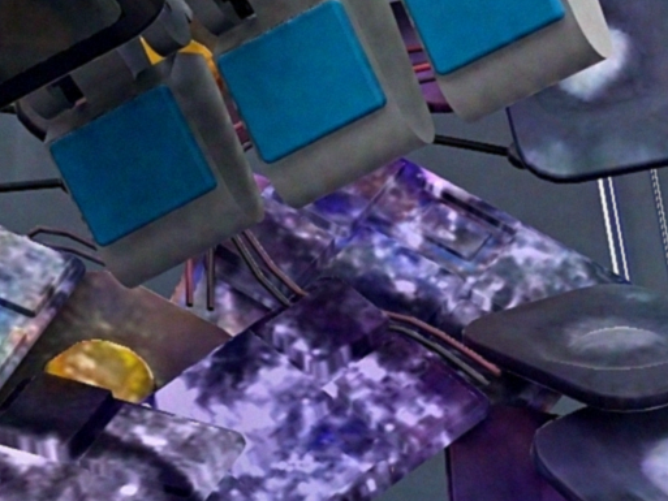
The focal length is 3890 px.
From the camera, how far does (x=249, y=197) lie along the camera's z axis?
2.021 feet

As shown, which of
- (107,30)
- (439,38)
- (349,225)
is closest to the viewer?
(107,30)

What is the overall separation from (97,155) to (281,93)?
3.3 centimetres

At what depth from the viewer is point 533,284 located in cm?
67.0

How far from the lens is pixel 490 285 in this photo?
669 millimetres

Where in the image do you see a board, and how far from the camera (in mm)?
[302,379], 637 mm

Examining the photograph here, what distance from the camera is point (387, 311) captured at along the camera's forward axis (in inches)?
25.48

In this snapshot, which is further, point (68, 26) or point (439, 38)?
point (439, 38)

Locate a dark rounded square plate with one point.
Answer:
[599,338]

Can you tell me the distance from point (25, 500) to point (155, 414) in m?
0.028

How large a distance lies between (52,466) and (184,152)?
0.183 ft

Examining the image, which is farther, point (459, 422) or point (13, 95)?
point (459, 422)

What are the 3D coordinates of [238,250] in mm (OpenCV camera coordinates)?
(-16, 0, 659)

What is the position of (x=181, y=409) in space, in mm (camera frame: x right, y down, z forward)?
(-25, 26, 635)

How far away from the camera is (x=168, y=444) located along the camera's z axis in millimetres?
623

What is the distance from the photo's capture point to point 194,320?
2.153ft

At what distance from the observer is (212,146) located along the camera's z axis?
61.2cm

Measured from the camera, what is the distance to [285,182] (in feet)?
1.979

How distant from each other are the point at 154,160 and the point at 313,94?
29 mm
